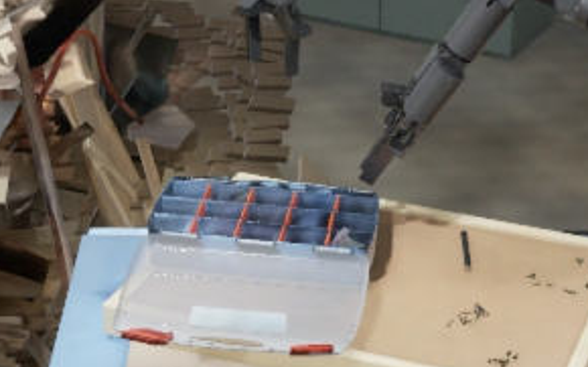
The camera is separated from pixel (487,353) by 190 cm.
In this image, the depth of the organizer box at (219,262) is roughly 201 cm.
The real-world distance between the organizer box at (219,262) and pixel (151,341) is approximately 20 cm.
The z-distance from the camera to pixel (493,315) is 198 cm.
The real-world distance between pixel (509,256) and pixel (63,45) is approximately 104 cm.
